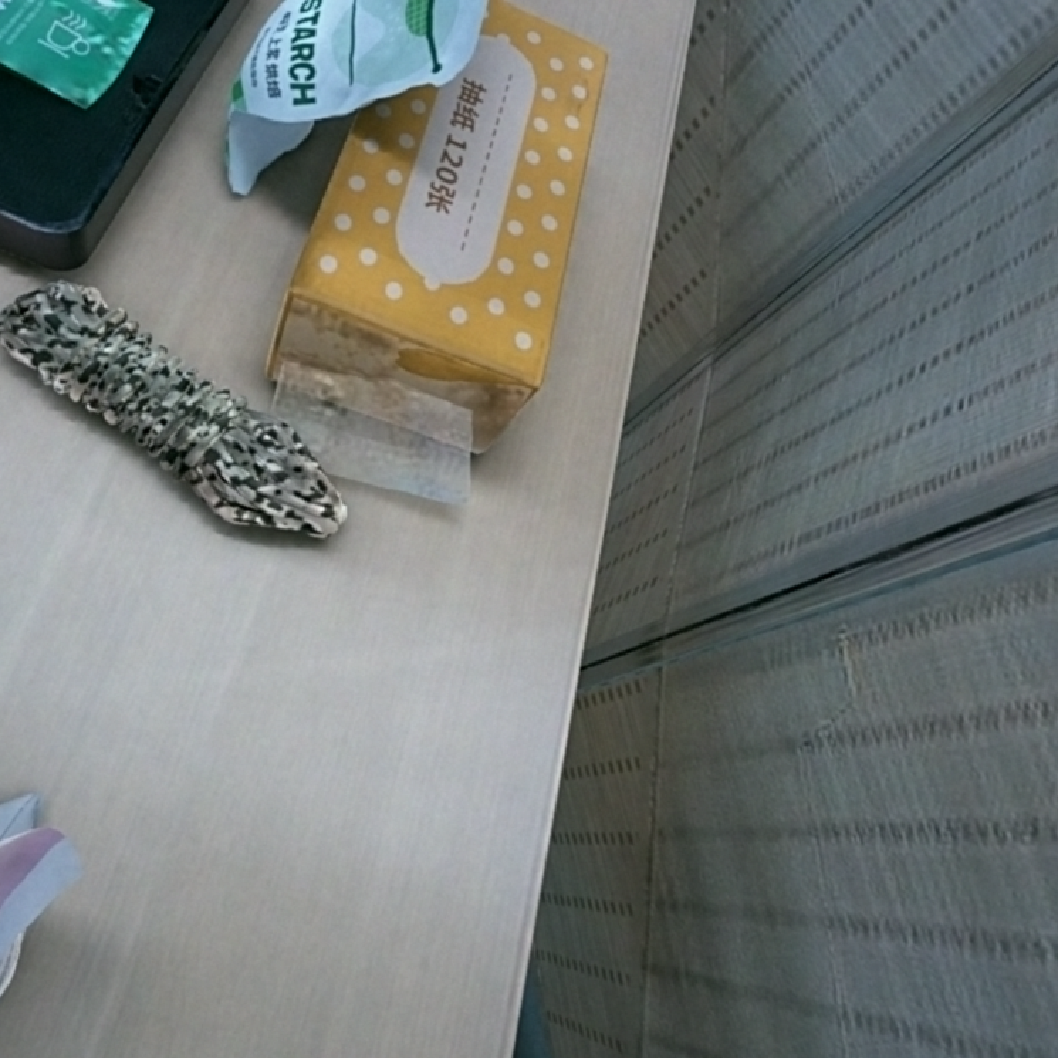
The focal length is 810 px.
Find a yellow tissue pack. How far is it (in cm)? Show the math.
Location: (492, 223)
Edges: (318, 212), (564, 274)
Size in pixels = √((564 − 318)² + (274 − 212)²) = 254 px
True size ≈ 12.9 cm
Depth = focal length × true size ÷ size in pixels = 810 × 12.9 ÷ 254 = 41.1 cm
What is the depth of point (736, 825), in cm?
68.4
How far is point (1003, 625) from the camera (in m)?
0.467
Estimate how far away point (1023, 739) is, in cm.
46.2
